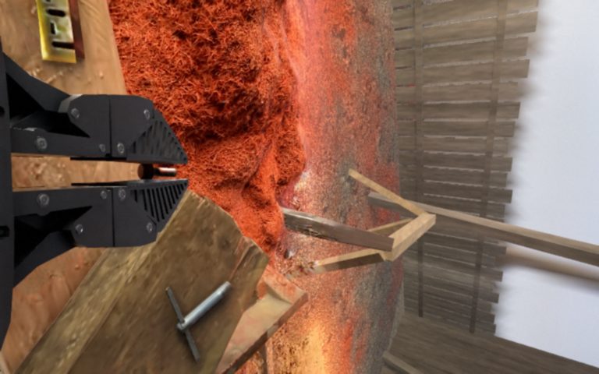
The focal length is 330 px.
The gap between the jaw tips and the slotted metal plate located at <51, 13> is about 8.4 inches.
